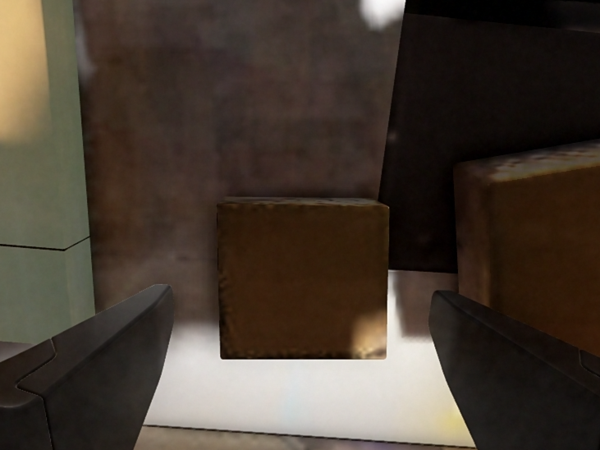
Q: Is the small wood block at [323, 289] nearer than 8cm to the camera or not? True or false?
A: false
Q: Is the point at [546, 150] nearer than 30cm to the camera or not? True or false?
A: true
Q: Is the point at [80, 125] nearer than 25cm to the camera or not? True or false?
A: true
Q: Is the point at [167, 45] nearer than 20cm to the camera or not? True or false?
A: true
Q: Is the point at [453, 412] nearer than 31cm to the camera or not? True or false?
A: true
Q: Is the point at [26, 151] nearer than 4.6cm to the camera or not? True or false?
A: false
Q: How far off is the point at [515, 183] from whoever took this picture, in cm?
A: 10.8cm from the camera.
